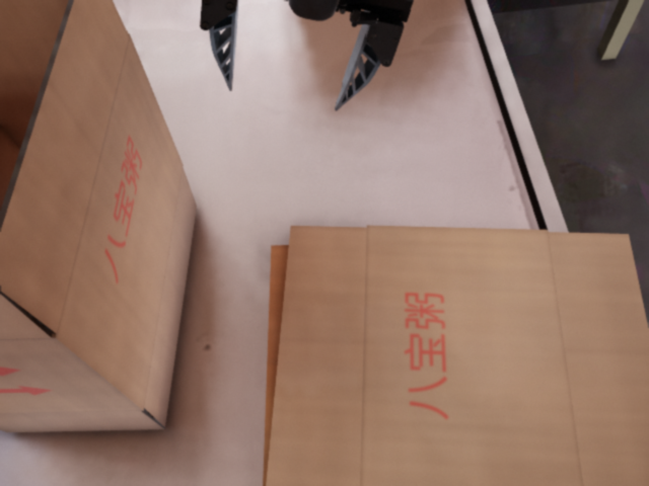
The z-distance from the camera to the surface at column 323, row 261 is 0.479 m.
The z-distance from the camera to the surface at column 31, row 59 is 0.417 m.
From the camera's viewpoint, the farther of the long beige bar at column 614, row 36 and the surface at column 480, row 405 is the long beige bar at column 614, row 36.
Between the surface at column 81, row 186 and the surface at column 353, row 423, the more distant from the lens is the surface at column 353, row 423.
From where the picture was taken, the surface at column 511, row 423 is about 0.414 m away.
